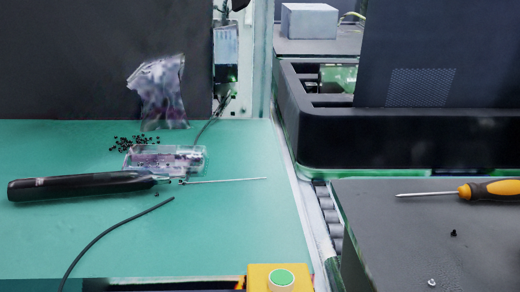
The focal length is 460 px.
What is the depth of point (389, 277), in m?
0.39
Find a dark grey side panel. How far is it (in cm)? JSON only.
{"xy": [408, 30], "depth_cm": 72.4}
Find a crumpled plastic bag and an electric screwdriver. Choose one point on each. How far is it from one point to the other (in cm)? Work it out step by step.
Crumpled plastic bag: pixel (167, 101), depth: about 91.8 cm
Electric screwdriver: pixel (96, 188), depth: about 65.4 cm
Difference in the image plane: about 13.7 cm
Depth difference = 91.8 - 65.4 = 26.4 cm
Straight-line distance = sqrt(difference in the image plane^2 + depth difference^2) = sqrt(13.7^2 + 26.4^2) = 29.7 cm
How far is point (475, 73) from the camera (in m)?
0.77
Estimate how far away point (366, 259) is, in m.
0.41
